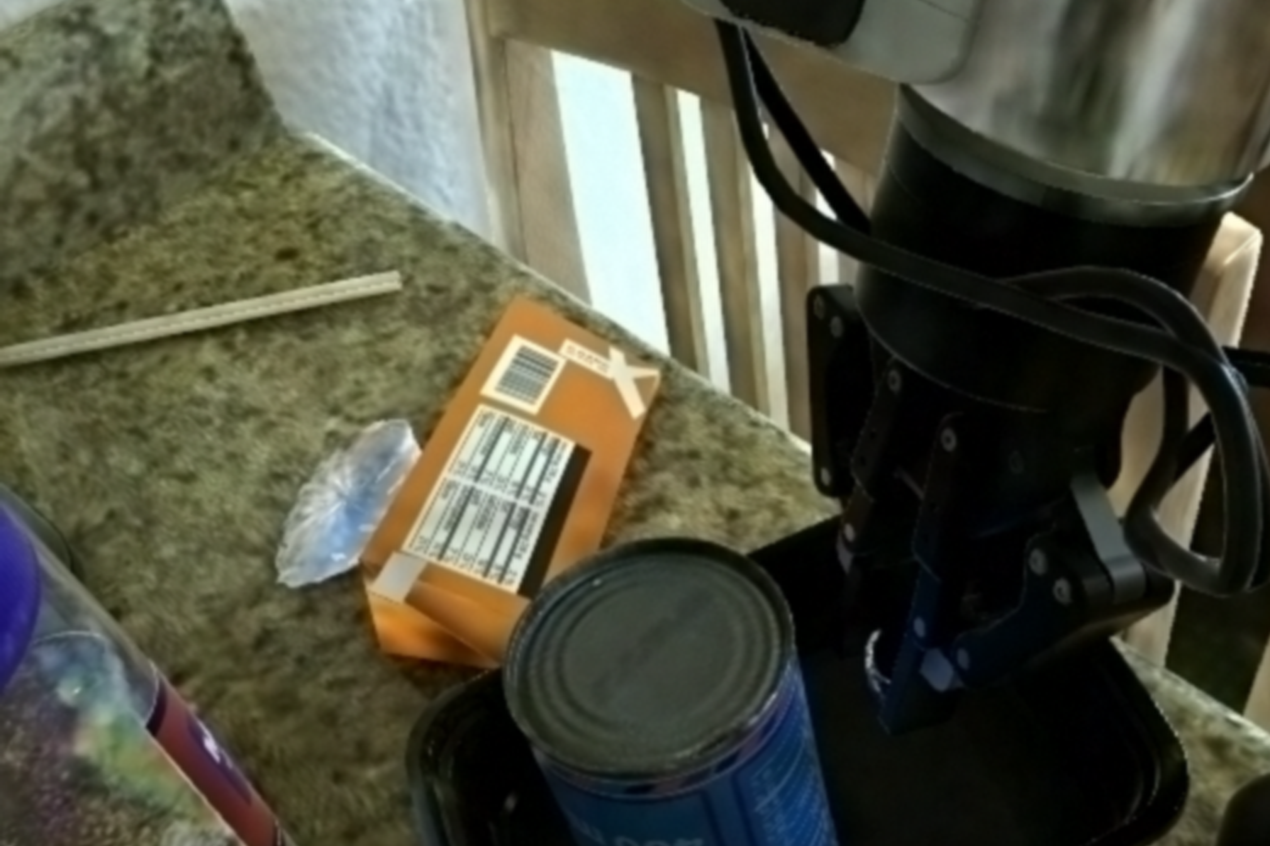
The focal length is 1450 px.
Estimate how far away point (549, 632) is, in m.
0.38
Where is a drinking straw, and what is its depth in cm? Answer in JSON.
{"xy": [30, 349], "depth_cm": 65.9}
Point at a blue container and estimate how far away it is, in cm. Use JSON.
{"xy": [652, 727], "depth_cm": 35.5}
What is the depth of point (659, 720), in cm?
35.6
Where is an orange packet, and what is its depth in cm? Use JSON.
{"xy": [442, 566], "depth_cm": 49.5}
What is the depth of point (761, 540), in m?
0.54
